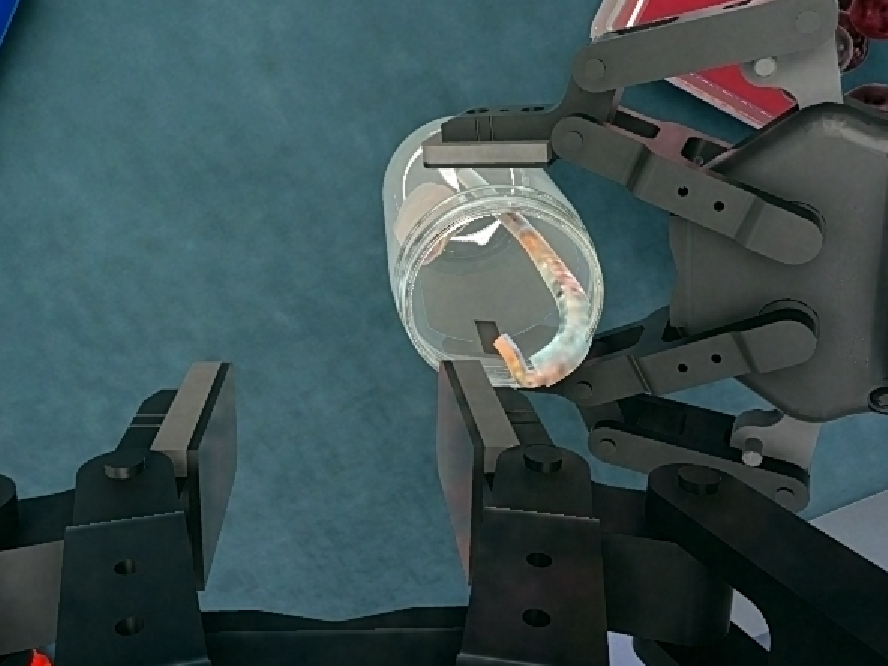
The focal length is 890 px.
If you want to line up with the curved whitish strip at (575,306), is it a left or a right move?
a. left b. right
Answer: b.
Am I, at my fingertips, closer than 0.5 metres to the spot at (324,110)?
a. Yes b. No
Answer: a.
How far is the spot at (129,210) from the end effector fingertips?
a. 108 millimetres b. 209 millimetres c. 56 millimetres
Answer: b.
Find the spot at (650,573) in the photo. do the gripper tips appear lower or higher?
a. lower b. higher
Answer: b.
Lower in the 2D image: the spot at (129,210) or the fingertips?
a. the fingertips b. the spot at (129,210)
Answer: a.
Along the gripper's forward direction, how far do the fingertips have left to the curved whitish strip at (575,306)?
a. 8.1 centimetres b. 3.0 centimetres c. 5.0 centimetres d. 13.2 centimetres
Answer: a.
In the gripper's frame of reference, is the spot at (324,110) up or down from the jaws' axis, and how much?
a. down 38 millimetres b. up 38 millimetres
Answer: b.
